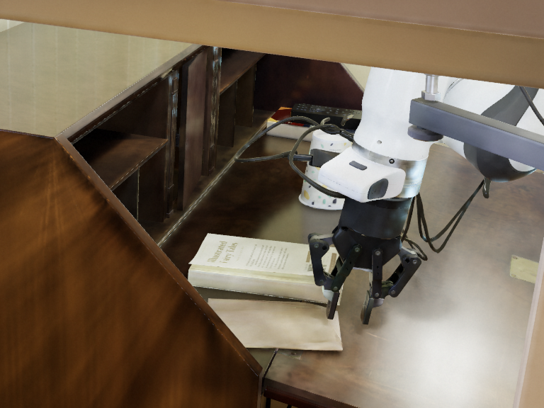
[INFO] less depth (the surface at <229, 359> vs the surface at <61, 70>): surface at <229, 359>
[INFO] camera-to-cream book at pixel <284, 263> distance (m): 1.34
[INFO] the surface at <196, 244>-the surface at <23, 83> closer to camera: surface at <23, 83>
[INFO] depth of the surface at <134, 365> (m): 1.13
[INFO] straight-line distance the cream book at pixel <284, 263> to the surface at <196, 244> (m): 0.16
[INFO] estimated 3D distance, the surface at <61, 70> to the surface at <83, 319> (m): 0.35
[INFO] the surface at <134, 365> / the surface at <23, 83> distance (m): 0.37
[INFO] est. distance the surface at <36, 339> to the surface at <229, 359> (m): 0.23
